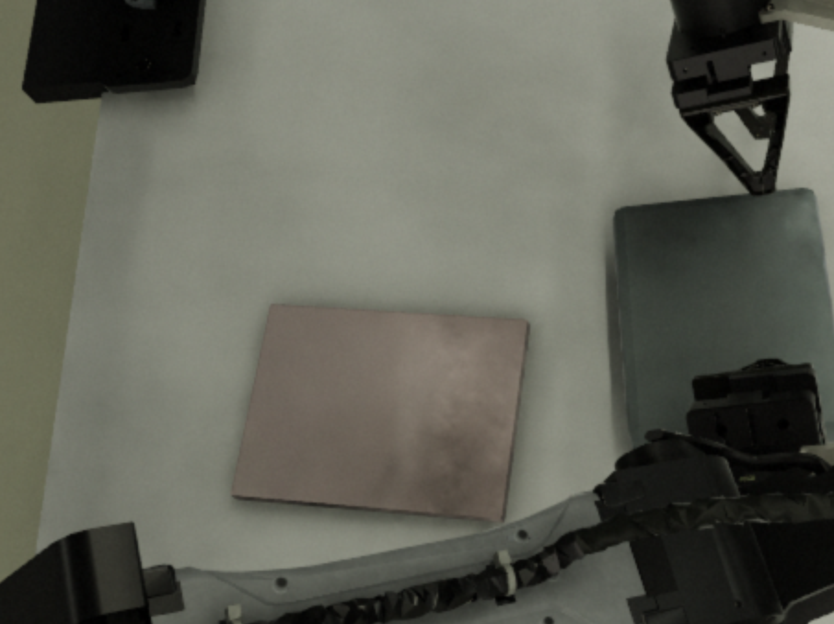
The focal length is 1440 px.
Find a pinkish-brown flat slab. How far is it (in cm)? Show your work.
Pixel: (361, 387)
Opposite edges: (250, 398), (517, 421)
Apparent size = sqrt((517 - 250)**2 + (421 - 398)**2) = 268 px
Actual size ~ 17.6 cm
Depth = focal length * actual size / apparent size = 1440 * 17.6 / 268 = 94.6 cm
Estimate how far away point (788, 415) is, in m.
0.70
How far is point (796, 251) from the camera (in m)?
0.88
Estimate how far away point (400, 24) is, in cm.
105.0
